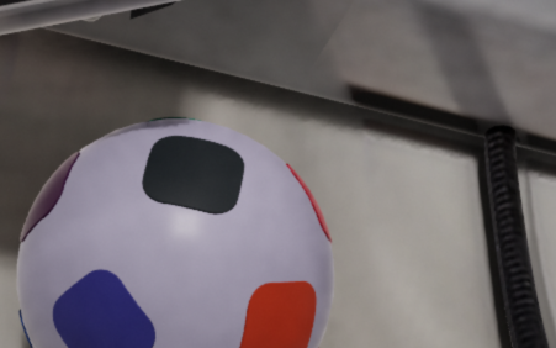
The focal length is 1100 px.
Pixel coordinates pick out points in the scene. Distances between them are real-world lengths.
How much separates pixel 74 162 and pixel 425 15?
0.369ft

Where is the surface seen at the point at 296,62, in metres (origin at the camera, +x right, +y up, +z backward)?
(0.005, 0.031, -0.307)

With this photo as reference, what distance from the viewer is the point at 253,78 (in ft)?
1.034

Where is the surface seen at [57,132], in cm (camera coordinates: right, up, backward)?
(-5.8, 1.1, -28.9)

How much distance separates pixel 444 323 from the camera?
0.297 meters

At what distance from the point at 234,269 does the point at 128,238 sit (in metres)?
0.020

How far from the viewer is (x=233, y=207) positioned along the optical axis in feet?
0.677

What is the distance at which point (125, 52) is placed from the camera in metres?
0.315

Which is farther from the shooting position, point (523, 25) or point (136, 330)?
point (523, 25)

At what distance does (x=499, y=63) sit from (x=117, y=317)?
148 mm

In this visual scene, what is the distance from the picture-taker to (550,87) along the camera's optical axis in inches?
12.29

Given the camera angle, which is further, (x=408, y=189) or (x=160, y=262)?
(x=408, y=189)

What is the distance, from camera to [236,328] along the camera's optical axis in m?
0.204

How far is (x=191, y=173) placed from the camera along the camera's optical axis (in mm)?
208

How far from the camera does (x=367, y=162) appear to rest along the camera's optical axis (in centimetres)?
32.3

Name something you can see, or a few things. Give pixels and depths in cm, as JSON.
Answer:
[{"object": "white ball", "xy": [180, 319], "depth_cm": 20.1}]

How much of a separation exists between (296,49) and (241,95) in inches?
1.04
